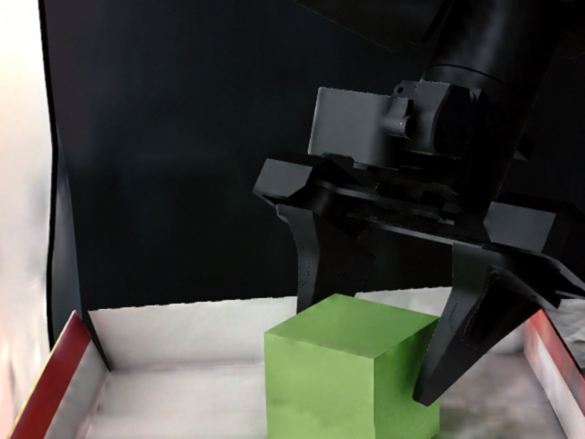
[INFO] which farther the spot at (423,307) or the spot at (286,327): the spot at (423,307)
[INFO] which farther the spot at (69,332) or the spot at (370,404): the spot at (69,332)
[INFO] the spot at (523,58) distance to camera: 58 cm
